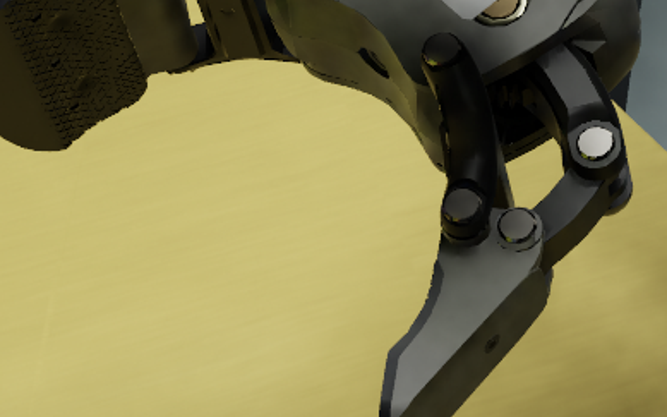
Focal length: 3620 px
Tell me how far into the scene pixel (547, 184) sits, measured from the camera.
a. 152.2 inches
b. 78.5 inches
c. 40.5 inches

c

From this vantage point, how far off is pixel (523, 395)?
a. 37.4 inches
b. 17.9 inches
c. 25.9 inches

a

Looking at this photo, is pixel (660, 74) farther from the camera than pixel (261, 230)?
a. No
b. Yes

b

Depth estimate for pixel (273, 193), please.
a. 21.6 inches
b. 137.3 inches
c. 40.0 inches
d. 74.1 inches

c

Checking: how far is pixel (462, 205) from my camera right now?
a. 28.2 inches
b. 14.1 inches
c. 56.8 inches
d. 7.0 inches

a

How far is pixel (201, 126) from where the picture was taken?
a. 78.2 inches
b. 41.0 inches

b

